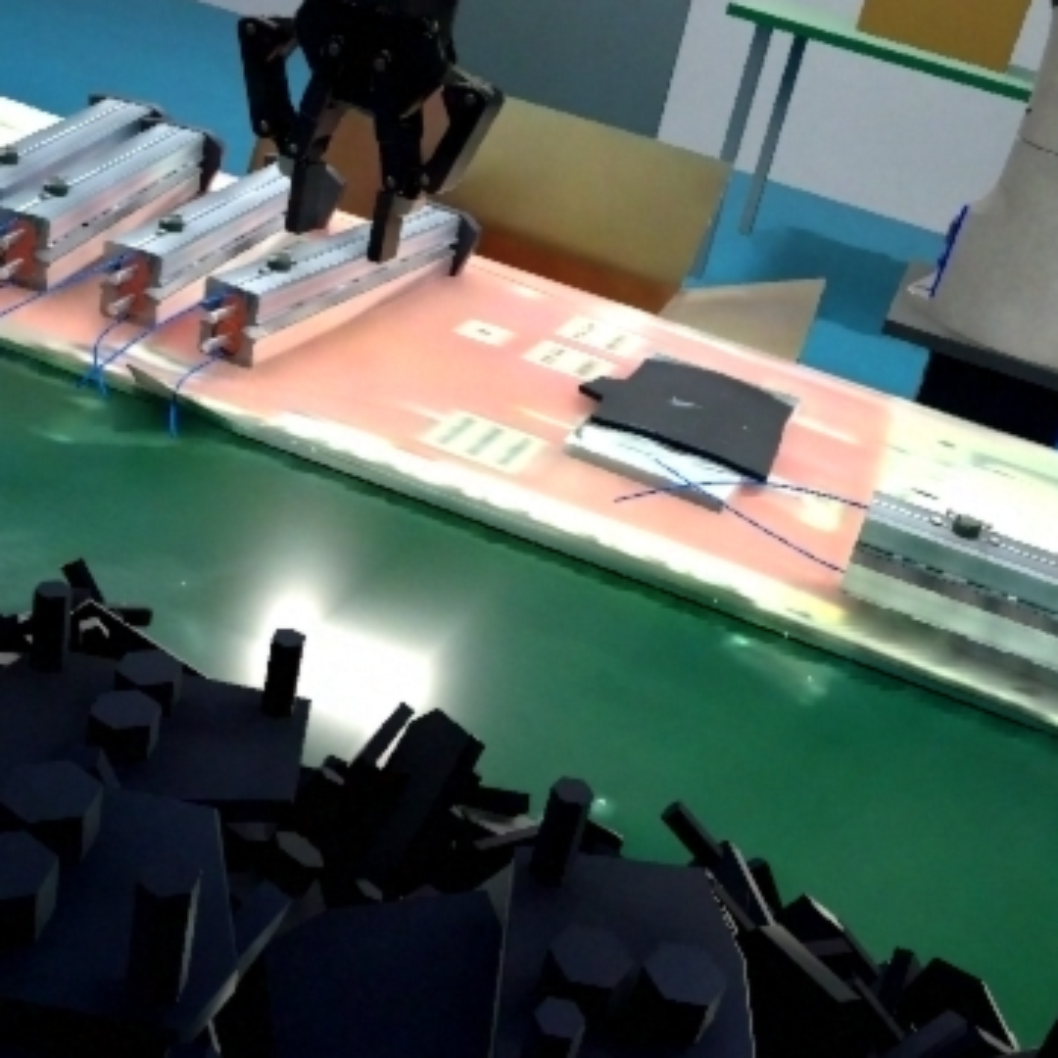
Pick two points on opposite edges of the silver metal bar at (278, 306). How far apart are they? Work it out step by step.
True size ≈ 4.5 cm
Opposite edges: (261, 258), (293, 347)
Size in pixels = sqrt((293 - 261)^2 + (347 - 258)^2) = 95 px
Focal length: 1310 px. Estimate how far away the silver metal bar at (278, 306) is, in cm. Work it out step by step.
Distance = focal length * true size / size in pixels = 1310 * 4.5 / 95 = 62.1 cm
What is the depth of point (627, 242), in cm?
130.0
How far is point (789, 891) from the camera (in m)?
0.393
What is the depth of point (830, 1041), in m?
0.195
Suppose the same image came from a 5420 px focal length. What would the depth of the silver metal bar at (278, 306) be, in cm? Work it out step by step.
Distance = focal length * true size / size in pixels = 5420 * 4.5 / 95 = 256.7 cm
